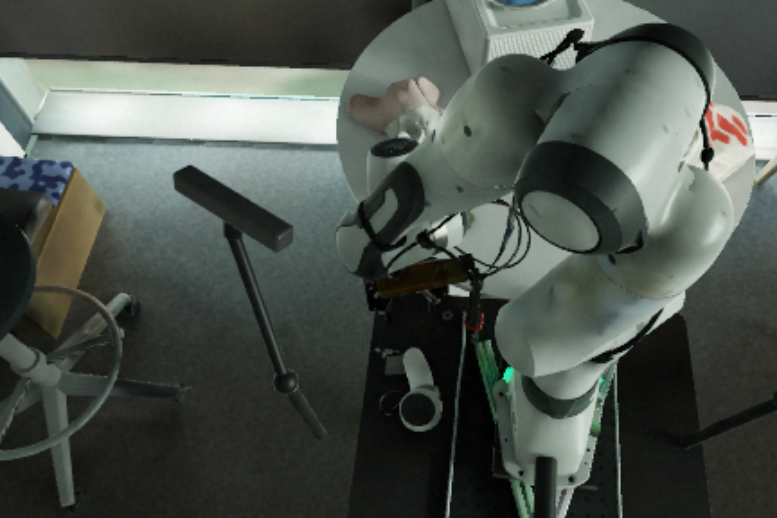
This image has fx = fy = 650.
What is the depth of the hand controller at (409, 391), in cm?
119.2
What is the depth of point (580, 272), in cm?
69.5
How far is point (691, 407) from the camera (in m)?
1.17
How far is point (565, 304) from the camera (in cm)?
73.1
